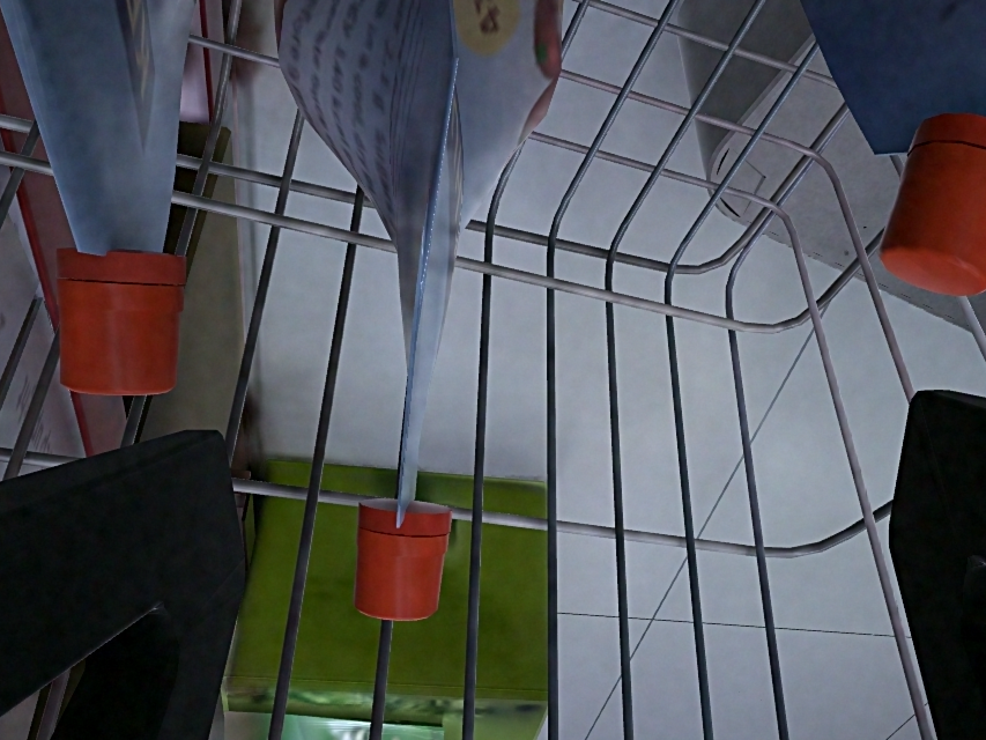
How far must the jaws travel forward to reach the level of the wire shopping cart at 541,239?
27.5 cm
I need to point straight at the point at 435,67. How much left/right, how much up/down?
Left 1.8 cm and up 1.8 cm
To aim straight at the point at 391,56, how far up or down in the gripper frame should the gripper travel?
Up 1.2 cm
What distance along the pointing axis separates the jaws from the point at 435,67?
7.8 cm
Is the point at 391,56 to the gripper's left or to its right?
Left
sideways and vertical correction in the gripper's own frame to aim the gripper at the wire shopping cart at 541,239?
Left 0.7 cm and down 7.5 cm
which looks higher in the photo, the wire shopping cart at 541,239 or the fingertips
The wire shopping cart at 541,239
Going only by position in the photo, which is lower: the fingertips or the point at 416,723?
The point at 416,723
